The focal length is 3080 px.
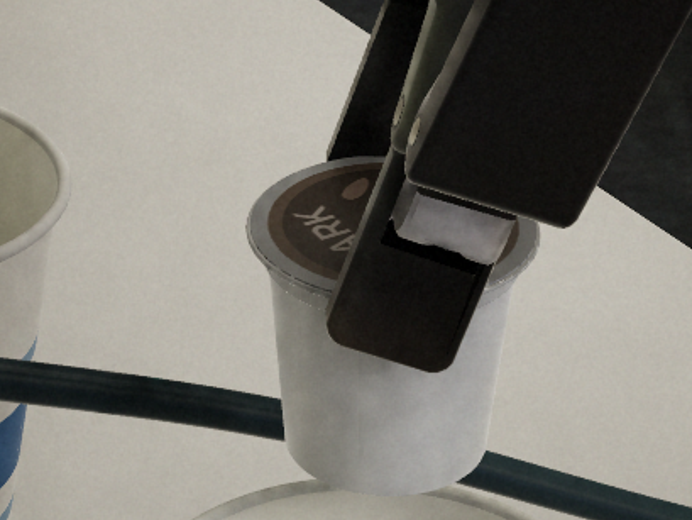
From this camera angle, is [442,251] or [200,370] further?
[200,370]

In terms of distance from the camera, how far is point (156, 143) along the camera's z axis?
91.2 centimetres

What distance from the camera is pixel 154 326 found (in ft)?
2.706

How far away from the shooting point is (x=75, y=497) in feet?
2.479

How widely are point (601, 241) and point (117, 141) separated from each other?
149 millimetres

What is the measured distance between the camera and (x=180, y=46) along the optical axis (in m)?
0.967

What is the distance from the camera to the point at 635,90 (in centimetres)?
44.2

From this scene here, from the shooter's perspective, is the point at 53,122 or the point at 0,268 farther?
the point at 53,122

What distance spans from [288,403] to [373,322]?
0.136 feet

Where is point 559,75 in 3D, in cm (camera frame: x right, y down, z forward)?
(3.1, -2.6, 44.2)

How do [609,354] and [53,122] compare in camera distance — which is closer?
[609,354]

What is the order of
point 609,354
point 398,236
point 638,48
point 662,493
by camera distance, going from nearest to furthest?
point 638,48, point 398,236, point 662,493, point 609,354

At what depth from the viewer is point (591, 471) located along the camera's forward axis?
77.4cm

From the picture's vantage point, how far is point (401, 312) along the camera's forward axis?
500mm

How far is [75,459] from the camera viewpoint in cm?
76.9

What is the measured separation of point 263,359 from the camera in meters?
0.813

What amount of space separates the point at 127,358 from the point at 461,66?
37.9 centimetres

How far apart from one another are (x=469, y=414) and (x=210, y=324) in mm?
301

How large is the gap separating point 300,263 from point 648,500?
148mm

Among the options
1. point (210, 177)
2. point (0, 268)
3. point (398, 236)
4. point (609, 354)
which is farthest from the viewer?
point (210, 177)

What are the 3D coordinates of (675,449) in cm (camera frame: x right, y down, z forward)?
(8.4, 4.8, 78.5)

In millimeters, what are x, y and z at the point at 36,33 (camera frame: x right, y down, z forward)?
(-98, -72, 971)

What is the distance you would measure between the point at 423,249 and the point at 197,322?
1.084ft
